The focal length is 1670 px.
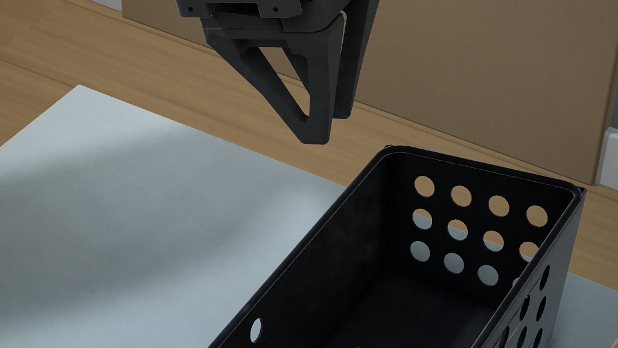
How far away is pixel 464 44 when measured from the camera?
7.641 ft

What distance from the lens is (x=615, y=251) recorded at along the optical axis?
88.10 inches

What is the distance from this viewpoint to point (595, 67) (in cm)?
223.9

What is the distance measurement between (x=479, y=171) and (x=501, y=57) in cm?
140.1

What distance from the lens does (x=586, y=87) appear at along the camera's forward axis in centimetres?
226.3

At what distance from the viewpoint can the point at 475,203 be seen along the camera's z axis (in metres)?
0.936

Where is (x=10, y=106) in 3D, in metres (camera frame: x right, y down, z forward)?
(-0.434, -0.098, 2.433)

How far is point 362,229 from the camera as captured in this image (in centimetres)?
93.9

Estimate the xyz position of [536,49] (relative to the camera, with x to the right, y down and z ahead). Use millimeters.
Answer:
(309, -169, 2273)

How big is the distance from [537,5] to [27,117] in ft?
2.453

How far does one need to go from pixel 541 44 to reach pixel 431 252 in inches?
52.94

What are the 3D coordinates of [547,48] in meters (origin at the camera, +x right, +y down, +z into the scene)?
(0.323, -0.170, 2.262)

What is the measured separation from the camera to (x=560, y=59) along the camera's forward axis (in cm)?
226.1

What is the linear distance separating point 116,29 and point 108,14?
46mm

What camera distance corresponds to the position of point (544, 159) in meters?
2.363

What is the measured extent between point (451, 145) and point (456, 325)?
58.28 inches

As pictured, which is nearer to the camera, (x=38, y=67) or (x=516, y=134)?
(x=516, y=134)

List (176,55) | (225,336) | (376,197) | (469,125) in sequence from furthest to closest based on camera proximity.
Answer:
(176,55), (469,125), (376,197), (225,336)

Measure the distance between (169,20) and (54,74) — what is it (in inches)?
8.09

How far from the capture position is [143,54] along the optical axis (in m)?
2.559

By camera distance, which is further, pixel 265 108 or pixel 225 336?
pixel 265 108

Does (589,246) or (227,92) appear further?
(227,92)

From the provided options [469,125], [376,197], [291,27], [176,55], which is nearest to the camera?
[291,27]
